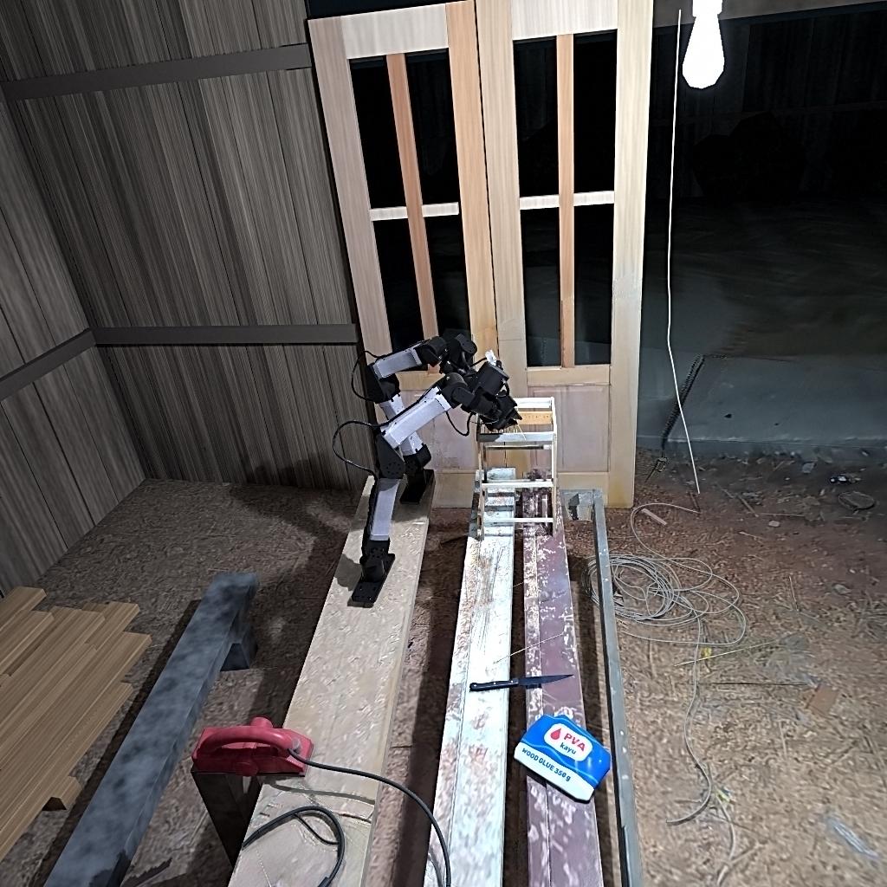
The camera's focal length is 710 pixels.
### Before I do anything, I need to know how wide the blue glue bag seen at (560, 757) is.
0.18 meters

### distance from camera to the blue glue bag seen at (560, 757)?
1.42 meters

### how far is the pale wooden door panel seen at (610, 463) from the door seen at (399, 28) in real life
1.86 meters

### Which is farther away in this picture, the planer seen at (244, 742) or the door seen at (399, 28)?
The door

